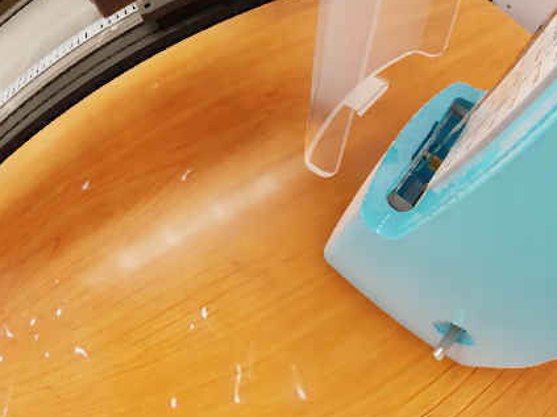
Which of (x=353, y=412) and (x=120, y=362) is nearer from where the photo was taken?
(x=353, y=412)

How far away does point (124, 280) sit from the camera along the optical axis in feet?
0.537

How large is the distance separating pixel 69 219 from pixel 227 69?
0.161m

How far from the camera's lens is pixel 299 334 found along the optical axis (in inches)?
5.64

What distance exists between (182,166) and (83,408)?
0.558 ft

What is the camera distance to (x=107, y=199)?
186 mm

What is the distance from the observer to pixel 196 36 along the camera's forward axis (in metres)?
0.237

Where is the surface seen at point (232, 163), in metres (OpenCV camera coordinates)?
(-0.028, -0.027, 0.183)

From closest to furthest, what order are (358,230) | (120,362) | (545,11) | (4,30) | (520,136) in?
(520,136), (358,230), (120,362), (545,11), (4,30)

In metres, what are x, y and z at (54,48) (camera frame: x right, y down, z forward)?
(-0.293, -0.207, 0.290)

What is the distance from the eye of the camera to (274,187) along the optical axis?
0.569 ft

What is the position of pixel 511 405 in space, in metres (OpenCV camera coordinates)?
(0.126, 0.109, 0.110)

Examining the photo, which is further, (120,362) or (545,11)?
(545,11)

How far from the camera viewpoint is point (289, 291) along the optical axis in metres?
0.152

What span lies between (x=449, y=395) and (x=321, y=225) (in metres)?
0.115

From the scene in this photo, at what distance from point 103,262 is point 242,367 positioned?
10.6 centimetres

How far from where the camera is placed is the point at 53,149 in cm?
21.3

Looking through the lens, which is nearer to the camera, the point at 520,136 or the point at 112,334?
the point at 520,136

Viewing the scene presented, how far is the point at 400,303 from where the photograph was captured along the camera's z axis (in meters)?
0.115

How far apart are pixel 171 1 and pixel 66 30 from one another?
21.6 centimetres

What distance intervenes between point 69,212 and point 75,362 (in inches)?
4.11

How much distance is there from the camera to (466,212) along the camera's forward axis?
56 millimetres

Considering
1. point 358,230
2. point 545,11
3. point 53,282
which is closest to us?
point 358,230
